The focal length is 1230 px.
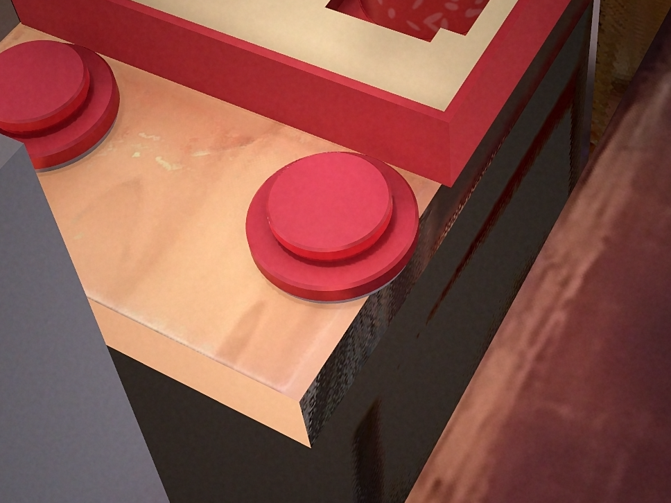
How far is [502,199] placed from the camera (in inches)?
34.89

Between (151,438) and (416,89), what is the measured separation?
1.300ft

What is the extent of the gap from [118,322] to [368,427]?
0.643 ft

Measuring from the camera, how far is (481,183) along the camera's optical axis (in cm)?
82.5

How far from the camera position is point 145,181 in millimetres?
724

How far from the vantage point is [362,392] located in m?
0.759

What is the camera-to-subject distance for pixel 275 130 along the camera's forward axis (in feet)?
2.421

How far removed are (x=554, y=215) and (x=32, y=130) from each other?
1.595 feet

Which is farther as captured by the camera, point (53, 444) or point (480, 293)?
point (480, 293)

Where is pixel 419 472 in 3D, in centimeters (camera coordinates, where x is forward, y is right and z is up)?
(94.4, 6.4, -17.1)

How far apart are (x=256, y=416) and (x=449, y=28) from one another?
26.4 cm

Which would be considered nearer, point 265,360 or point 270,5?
point 265,360

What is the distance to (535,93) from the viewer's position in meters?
0.862

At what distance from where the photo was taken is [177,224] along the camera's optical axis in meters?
0.703

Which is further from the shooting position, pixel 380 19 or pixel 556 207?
pixel 556 207

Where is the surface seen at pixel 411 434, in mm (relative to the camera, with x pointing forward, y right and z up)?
(889, 55, -133)

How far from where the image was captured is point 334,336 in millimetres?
649

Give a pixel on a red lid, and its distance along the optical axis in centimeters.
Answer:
(338, 222), 64.9 centimeters
